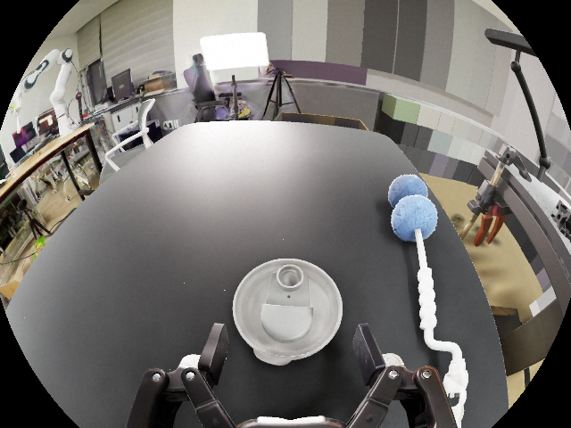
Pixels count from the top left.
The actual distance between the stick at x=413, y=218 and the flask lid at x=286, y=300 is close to 15.7 cm.
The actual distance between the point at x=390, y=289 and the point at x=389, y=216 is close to 11.8 cm.
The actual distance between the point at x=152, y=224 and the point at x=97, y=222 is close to 12.6 cm.
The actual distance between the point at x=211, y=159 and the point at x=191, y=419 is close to 40.7 cm.
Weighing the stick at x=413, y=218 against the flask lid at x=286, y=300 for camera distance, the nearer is the flask lid.
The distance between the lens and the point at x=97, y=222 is 23.6 cm.
